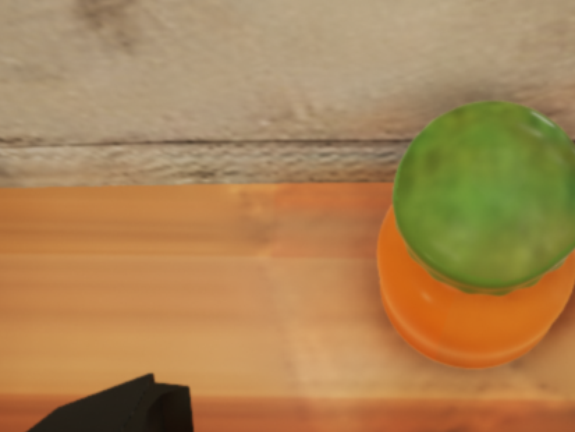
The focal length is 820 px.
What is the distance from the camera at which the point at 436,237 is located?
122mm

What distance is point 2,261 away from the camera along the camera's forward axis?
178mm

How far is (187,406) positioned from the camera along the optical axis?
8.4cm

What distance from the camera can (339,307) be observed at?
0.166 m

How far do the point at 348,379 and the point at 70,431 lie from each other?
0.091 metres

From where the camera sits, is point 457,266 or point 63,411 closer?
point 63,411

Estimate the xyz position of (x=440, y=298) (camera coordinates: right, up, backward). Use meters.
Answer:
(0.026, -0.014, -0.138)

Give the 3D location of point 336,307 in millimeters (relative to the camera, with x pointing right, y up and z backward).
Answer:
(10, -18, -166)

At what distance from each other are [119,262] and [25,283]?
19 mm

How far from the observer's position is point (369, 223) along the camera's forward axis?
6.81 inches

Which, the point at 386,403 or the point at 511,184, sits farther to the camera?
the point at 386,403

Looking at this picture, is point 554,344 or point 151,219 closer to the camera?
point 554,344

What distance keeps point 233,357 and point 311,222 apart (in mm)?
33

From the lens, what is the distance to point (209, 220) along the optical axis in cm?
17.7

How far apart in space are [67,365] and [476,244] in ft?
0.291

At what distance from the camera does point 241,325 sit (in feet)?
0.546

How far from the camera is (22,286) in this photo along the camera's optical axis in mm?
175

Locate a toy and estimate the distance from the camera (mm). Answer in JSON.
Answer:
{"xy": [454, 243], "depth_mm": 121}
